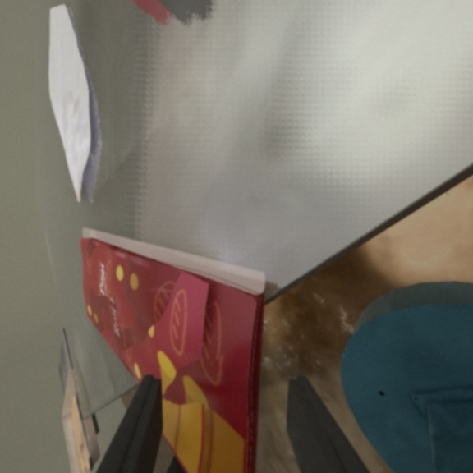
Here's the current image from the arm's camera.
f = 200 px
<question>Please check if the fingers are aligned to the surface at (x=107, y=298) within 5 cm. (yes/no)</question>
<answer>No.</answer>
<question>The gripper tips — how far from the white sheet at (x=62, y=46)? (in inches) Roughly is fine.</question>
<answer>About 17 in.</answer>
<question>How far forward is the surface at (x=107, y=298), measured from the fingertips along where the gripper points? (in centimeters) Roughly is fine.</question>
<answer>Approx. 11 cm.</answer>
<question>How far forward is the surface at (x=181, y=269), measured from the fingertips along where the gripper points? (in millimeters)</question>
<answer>Close to 38 mm.</answer>
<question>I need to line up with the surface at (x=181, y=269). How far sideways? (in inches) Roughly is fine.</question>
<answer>That's 1 in to the left.</answer>
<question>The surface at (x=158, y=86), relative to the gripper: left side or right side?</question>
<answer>left</answer>
